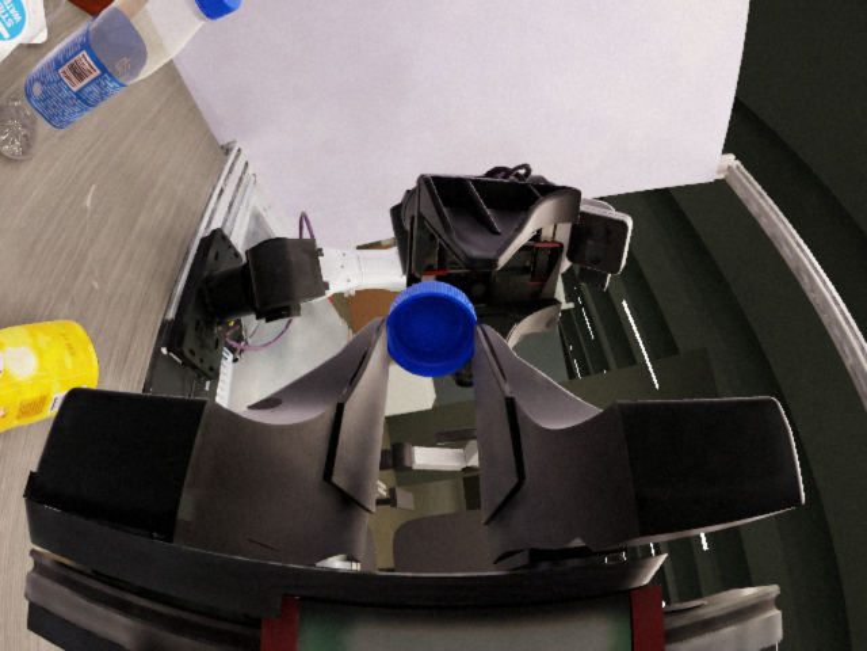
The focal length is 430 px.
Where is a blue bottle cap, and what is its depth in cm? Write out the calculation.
Location: (438, 331)
Edge pixels: (432, 281), (432, 376)
Size in the image = 376 - 281 = 95 px
Real size ≈ 3.2 cm
Distance = focal length · real size / size in the image = 430 · 3.2 / 95 = 14.5 cm
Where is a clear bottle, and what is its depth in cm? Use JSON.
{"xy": [77, 58], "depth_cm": 17.2}
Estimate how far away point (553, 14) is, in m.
0.51
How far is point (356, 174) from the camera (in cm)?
72.7
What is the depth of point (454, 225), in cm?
20.3
